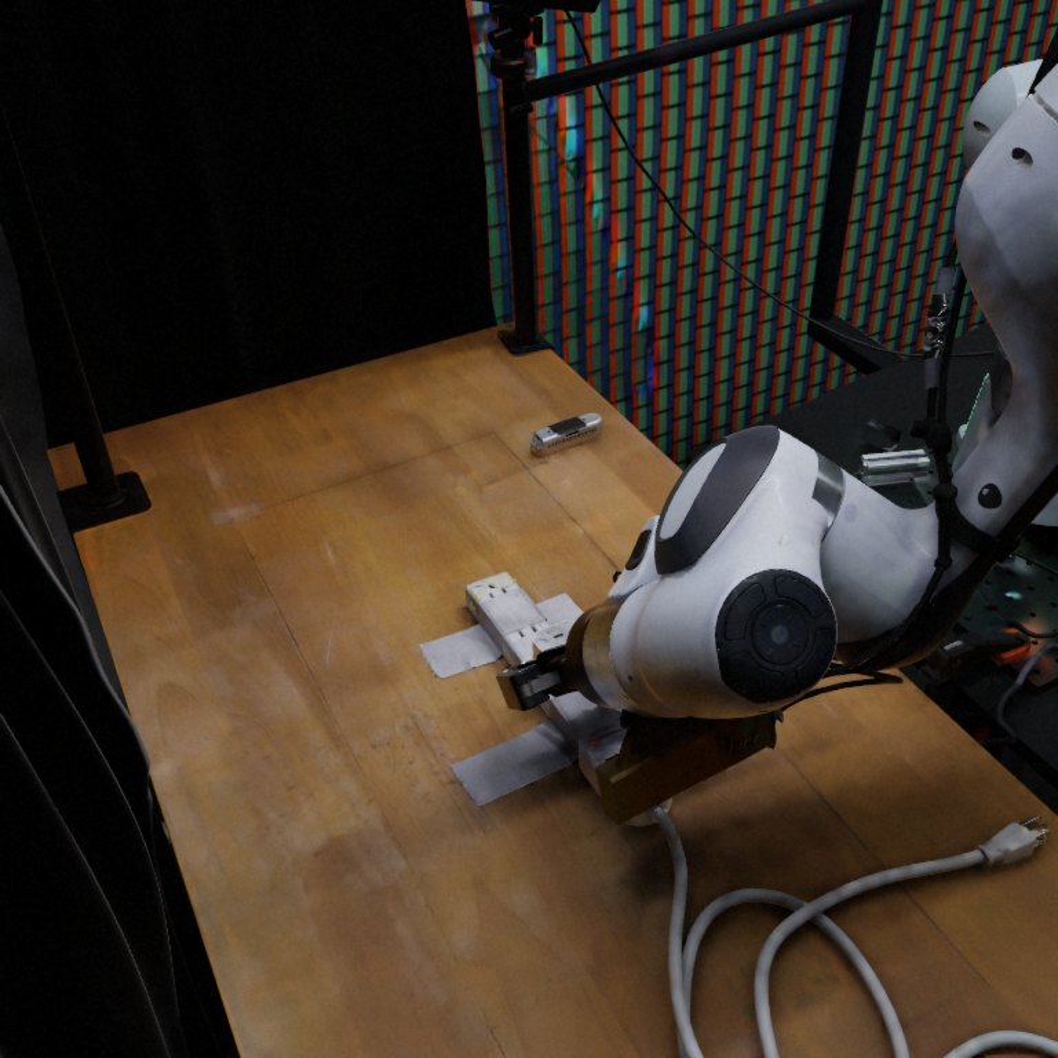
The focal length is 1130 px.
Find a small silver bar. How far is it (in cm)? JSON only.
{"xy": [564, 434], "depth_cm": 122.5}
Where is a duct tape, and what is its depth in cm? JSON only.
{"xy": [511, 608], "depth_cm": 100.3}
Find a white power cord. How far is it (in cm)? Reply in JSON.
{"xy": [1014, 838], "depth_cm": 81.0}
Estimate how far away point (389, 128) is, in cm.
130.0
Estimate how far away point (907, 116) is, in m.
1.779
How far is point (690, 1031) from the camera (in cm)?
70.1
